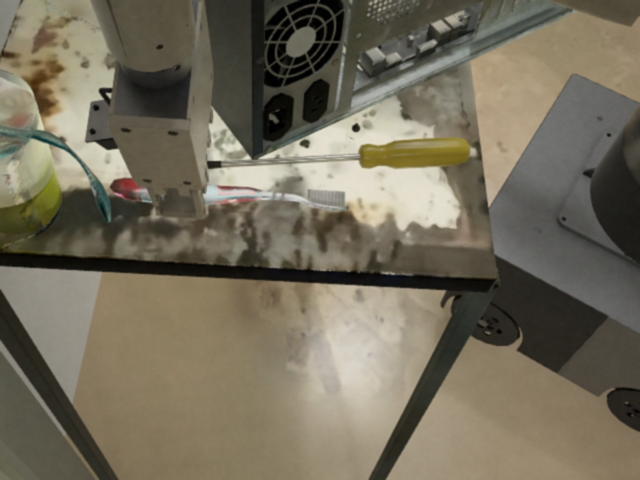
Depth estimate for the curved teal strip at (101, 204), please.
[1] 73.1 cm [2] 46.7 cm [3] 19.0 cm [4] 29.8 cm
Answer: 2
the camera and point (513, 227) more than 50 cm apart?
[1] Yes [2] No
Answer: 1
Checking: how far is point (114, 41) from my camera right now?
[1] 67.4 cm [2] 32.0 cm
Answer: 2
Distance, the curved teal strip at (101, 204) to the yellow handled screwdriver at (426, 147)?
[1] 3.8 cm [2] 13.9 cm [3] 7.3 cm [4] 26.7 cm
Answer: 4
